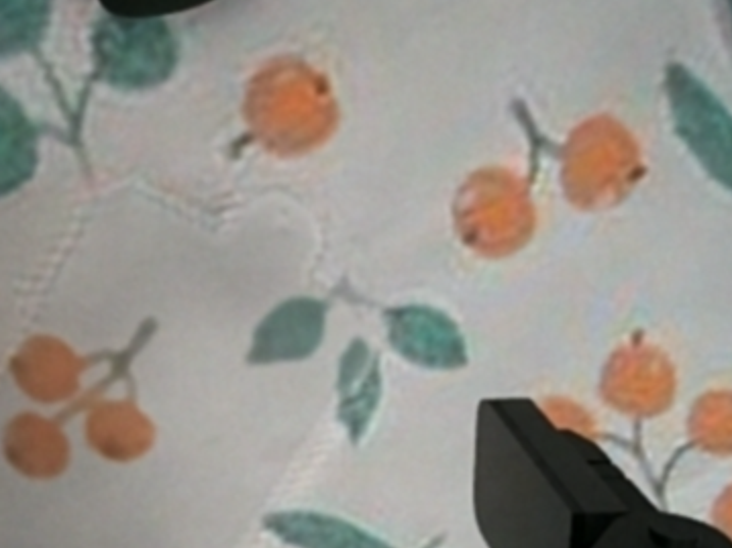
What is the Euclidean distance between the spot at pixel (15, 233) and the spot at pixel (629, 72)? In centimeters, please. Roughly is fine. Spell it out. Sixteen centimetres
Along the viewing direction, how far away is the spot at pixel (629, 72)? In centimeters, please. Roughly is fine. Spell it out. Twenty-five centimetres
Measure the straight-line distance from the spot at pixel (380, 111) to the spot at pixel (610, 82). In centimeters, please. Roughly is fine. Spell it out. Six centimetres
which of the spot at pixel (718, 347) and the spot at pixel (15, 233) does the camera see from farther away The spot at pixel (718, 347)
How far does the spot at pixel (137, 257) sit from the spot at pixel (631, 306)? In centimeters, please. Roughly is fine. Spell it out. Thirteen centimetres
